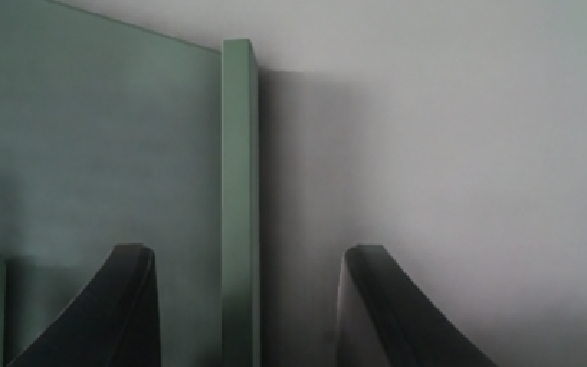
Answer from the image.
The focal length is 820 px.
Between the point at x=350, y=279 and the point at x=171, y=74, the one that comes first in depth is the point at x=350, y=279.
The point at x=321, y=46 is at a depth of 6.0 in.
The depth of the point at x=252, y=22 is 6.1 in.
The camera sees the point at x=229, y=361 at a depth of 4.9 in.
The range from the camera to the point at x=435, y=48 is 5.9 in.
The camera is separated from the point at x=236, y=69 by 5.5 in.
